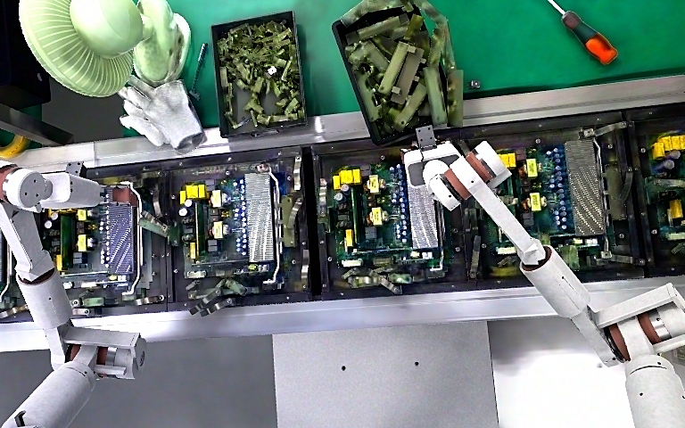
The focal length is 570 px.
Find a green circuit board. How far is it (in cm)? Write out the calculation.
Position in the image: (248, 216)
Edges: (231, 177), (237, 274)
Size in the image = sqrt((237 - 231)^2 + (274 - 177)^2) = 97 px
Actual size ≈ 20.3 cm
Distance = focal length * actual size / size in the image = 570 * 20.3 / 97 = 119.3 cm
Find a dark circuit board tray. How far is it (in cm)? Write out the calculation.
Position in the image: (239, 291)
Edges: (216, 155), (233, 306)
Size in the image = sqrt((233 - 216)^2 + (306 - 155)^2) = 152 px
Actual size ≈ 31.2 cm
Distance = focal length * actual size / size in the image = 570 * 31.2 / 152 = 117.0 cm
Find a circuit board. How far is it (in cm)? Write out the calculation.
Position in the image: (373, 220)
Edges: (335, 222), (448, 213)
Size in the image = sqrt((448 - 335)^2 + (222 - 213)^2) = 113 px
Actual size ≈ 22.3 cm
Distance = focal length * actual size / size in the image = 570 * 22.3 / 113 = 112.5 cm
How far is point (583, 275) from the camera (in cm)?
104.6
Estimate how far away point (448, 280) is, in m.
1.093
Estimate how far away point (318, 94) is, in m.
1.162
